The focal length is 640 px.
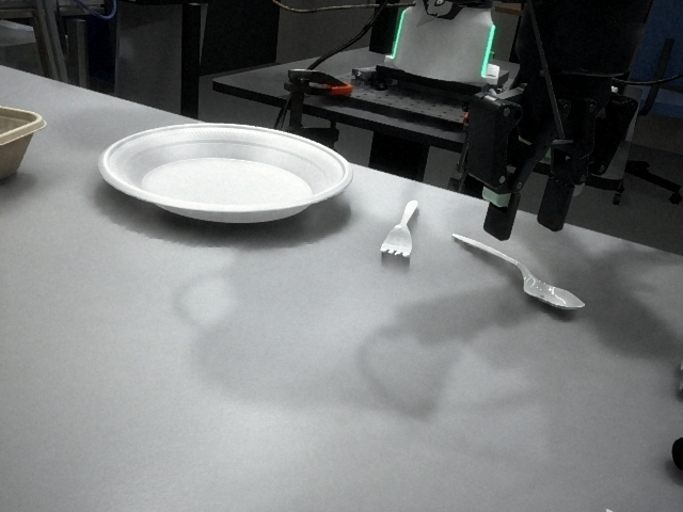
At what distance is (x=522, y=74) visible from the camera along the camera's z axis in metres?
0.415

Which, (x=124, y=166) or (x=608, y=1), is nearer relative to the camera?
(x=608, y=1)

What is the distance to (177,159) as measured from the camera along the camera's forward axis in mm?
633

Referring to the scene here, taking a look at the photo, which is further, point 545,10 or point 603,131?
point 603,131

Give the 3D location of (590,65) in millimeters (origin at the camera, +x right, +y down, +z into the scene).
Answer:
(153, -117, 392)

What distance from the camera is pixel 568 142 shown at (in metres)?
0.446

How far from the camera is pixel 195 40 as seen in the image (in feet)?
6.220

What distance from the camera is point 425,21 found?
0.949 metres

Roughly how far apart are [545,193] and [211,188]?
0.950 ft

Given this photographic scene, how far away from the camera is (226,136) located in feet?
2.179

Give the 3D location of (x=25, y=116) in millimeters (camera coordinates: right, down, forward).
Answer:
(-277, -122, 559)

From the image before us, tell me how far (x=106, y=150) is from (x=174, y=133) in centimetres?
9.1

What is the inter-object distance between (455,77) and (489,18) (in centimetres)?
10.1

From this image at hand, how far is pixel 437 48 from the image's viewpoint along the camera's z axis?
94.9 centimetres

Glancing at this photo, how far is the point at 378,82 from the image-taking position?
1.004 m

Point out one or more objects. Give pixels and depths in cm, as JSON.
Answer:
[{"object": "white spoon", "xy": [550, 298], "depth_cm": 47.8}, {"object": "fork", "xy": [400, 246], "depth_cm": 52.1}, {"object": "white plate", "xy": [200, 156], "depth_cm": 64.8}]

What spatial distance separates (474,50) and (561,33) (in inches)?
23.45

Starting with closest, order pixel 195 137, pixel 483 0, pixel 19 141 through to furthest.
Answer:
pixel 483 0
pixel 19 141
pixel 195 137
